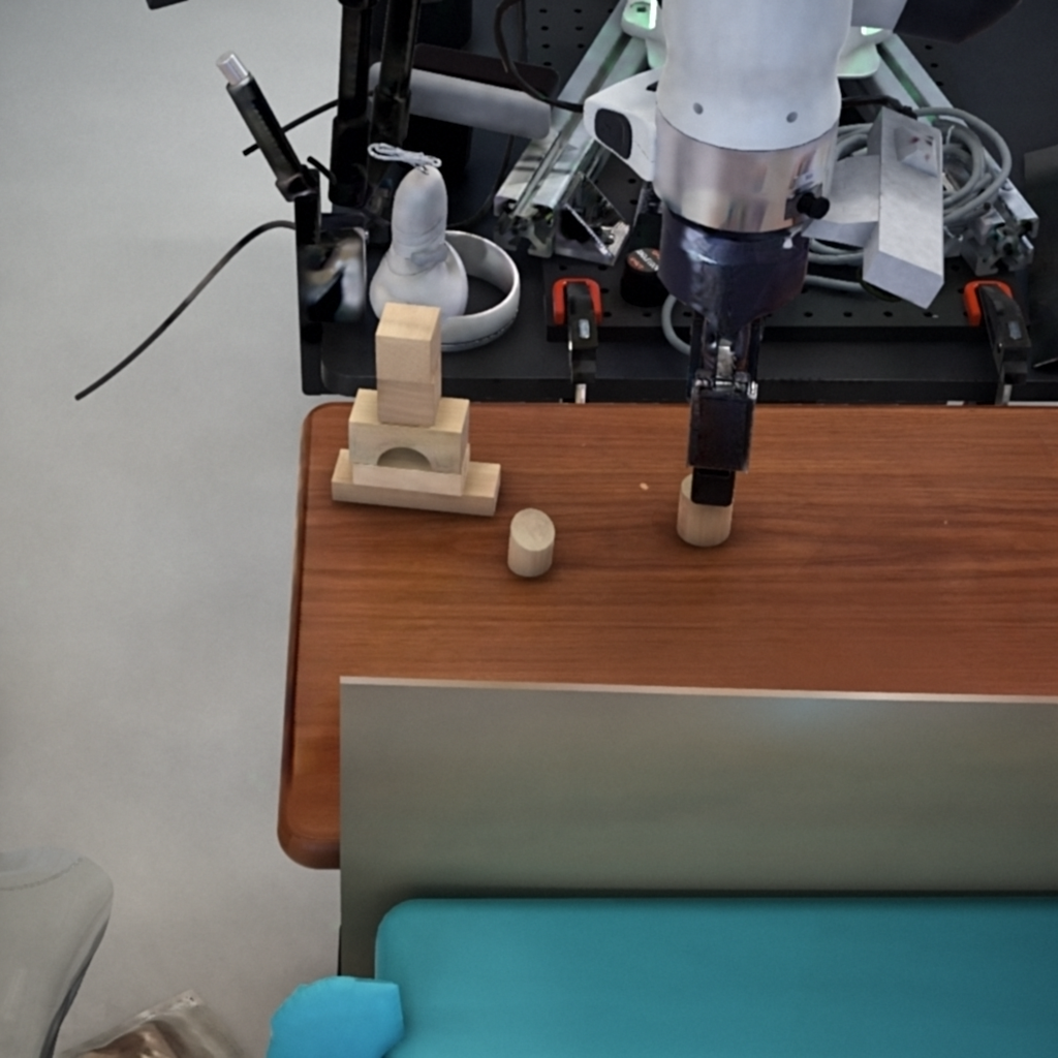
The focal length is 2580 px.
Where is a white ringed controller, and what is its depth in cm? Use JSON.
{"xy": [414, 253], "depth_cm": 157.6}
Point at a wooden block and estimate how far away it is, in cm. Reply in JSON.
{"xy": [421, 348], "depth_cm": 134.7}
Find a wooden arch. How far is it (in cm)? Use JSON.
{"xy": [450, 450], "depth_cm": 138.8}
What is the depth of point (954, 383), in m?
1.603
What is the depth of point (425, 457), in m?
1.409
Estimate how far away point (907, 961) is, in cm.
119.0
